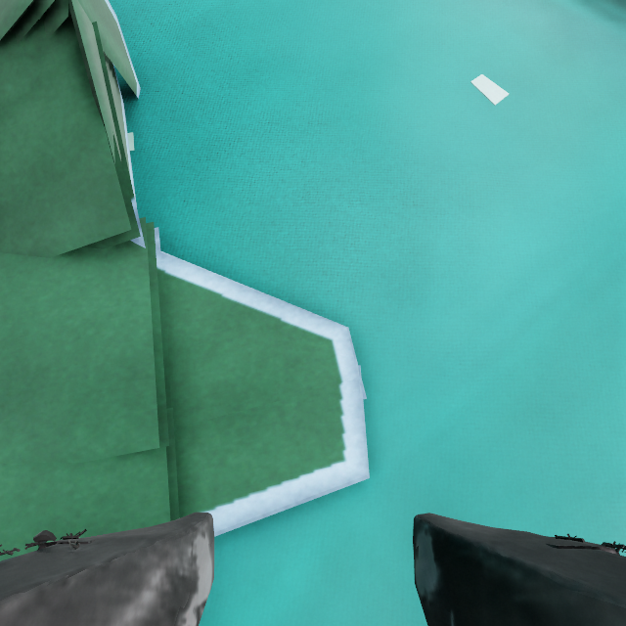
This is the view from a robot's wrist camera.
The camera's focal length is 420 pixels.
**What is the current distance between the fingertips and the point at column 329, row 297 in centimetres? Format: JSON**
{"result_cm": 11.0}

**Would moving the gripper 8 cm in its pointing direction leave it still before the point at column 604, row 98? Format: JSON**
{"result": true}

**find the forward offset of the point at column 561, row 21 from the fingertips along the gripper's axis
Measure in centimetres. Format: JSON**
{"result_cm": 17.9}

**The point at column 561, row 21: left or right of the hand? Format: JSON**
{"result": "right"}

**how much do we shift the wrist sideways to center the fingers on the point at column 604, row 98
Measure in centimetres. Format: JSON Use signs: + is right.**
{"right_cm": 15.1}

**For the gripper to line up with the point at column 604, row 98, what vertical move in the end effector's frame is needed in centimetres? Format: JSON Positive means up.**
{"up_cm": 14.3}

